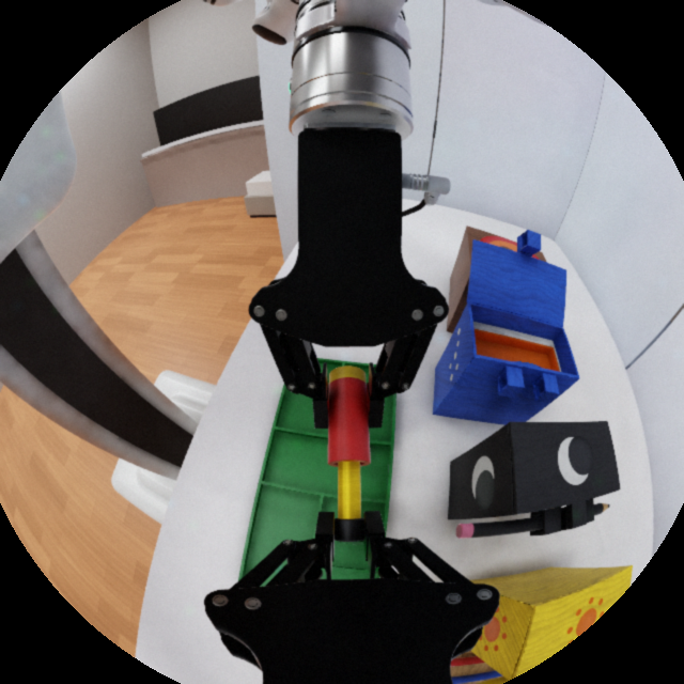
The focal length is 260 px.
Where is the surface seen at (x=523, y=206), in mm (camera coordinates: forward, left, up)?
(473, -448, 334)

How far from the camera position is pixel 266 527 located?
0.550 feet

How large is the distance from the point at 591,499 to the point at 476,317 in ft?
0.550

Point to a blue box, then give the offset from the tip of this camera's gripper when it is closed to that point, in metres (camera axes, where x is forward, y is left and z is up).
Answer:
[483, 389], offset (0.070, -0.107, 0.056)

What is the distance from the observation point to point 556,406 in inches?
8.97

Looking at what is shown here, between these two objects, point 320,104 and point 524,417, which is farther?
point 524,417

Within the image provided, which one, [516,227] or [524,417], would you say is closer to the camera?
[524,417]

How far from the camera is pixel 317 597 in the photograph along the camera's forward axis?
5.2 centimetres

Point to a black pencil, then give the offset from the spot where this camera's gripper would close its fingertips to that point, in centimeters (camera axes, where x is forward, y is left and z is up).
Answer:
(511, 528), offset (-1.8, -8.6, -0.6)

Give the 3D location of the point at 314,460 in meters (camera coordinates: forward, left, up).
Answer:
(0.206, 0.023, -0.101)

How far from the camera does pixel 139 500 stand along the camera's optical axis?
0.500 m

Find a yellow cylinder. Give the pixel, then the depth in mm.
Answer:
(346,479), 119 mm

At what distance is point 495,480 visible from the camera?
0.122 meters

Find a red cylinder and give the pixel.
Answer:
(353,447)

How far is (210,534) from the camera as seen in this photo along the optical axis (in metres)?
0.160

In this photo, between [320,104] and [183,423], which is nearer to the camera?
[320,104]

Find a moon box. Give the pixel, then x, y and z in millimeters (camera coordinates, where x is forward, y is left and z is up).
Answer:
(516, 469), at (106, -93, -68)

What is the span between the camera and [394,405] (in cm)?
23.1

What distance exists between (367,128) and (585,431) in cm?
21.4

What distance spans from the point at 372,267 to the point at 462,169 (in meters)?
0.573

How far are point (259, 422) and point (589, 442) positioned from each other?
0.271 meters

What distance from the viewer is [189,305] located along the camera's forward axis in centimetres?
142.0
